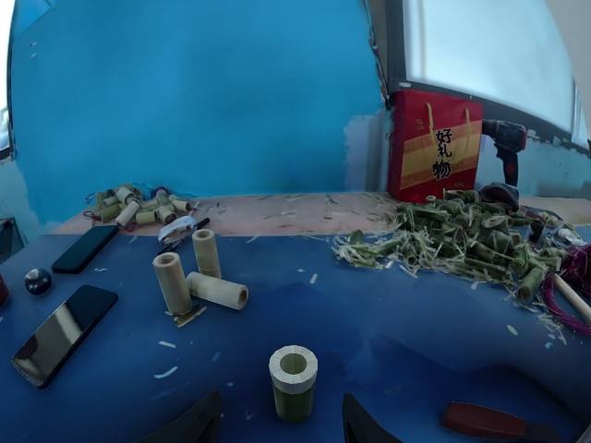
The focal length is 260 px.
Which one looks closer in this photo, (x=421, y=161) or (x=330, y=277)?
(x=330, y=277)

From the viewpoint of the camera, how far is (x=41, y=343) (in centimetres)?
15.5

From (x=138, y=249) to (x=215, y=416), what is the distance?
342 mm

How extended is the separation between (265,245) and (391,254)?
0.185 m

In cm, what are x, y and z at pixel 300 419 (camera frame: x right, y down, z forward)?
(0.3, 13.4, 13.9)

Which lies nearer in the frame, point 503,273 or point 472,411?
point 472,411

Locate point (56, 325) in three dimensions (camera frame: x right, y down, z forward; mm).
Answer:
(-268, 117, 184)

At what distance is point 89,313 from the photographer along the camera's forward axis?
8.36 inches

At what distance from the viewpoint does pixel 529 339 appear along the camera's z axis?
17.4cm

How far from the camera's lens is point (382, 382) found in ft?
0.559

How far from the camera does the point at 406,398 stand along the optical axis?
6.05 inches

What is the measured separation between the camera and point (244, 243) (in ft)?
1.256

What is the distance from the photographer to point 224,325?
232 millimetres

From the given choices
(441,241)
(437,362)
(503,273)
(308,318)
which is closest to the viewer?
(437,362)

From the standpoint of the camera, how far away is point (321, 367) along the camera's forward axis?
0.189 m

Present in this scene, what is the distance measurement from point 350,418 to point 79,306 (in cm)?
30.8

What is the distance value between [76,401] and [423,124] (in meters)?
0.683
